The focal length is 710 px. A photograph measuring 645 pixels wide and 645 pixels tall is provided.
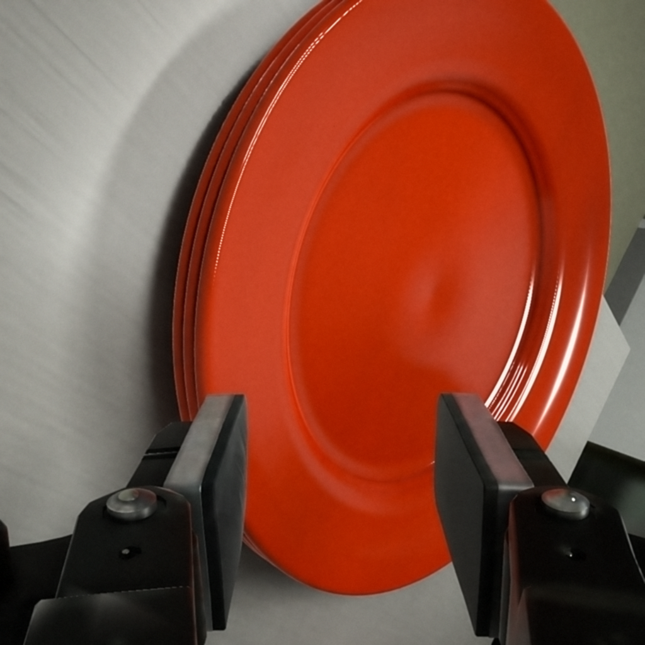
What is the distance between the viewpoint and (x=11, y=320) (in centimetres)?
20.6

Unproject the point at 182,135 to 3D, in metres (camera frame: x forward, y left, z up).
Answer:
(0.231, 0.046, 0.061)

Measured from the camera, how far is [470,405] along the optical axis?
0.373ft

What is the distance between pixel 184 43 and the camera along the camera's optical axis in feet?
0.736

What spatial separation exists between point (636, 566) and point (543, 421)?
32.1cm

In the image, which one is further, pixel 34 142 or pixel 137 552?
pixel 34 142

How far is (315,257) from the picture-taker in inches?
10.20

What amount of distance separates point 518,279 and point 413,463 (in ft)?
0.354

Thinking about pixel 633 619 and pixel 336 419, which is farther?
pixel 336 419

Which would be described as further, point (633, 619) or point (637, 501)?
point (637, 501)

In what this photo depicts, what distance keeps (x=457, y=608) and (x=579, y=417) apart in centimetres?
15.4

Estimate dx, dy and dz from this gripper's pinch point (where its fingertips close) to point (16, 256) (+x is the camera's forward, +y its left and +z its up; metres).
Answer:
(0.076, 0.091, 0.041)

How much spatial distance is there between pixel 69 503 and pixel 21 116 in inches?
4.77

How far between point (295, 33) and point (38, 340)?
0.409 ft

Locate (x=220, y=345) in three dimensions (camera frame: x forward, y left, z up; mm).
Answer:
(218, 31, -7)

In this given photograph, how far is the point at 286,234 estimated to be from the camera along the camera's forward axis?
233 mm

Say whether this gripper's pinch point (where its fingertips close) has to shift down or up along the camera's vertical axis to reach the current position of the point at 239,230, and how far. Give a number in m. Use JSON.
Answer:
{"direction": "up", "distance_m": 0.050}

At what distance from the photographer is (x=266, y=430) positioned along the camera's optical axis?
0.243 m

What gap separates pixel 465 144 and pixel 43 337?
0.190 metres

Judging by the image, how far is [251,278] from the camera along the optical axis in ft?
0.731

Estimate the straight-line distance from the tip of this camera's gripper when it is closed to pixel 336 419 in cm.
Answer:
16.0

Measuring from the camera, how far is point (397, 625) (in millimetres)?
382

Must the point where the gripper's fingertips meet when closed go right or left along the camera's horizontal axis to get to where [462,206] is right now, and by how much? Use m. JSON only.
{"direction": "right", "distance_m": 0.058}

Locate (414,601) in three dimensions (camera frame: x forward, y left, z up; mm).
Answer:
(389, -51, -153)

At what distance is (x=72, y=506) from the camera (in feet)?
0.763

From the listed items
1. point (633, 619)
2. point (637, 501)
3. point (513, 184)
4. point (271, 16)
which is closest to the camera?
point (633, 619)

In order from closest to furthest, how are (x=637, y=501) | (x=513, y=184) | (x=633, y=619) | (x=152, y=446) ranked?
(x=633, y=619) → (x=152, y=446) → (x=513, y=184) → (x=637, y=501)
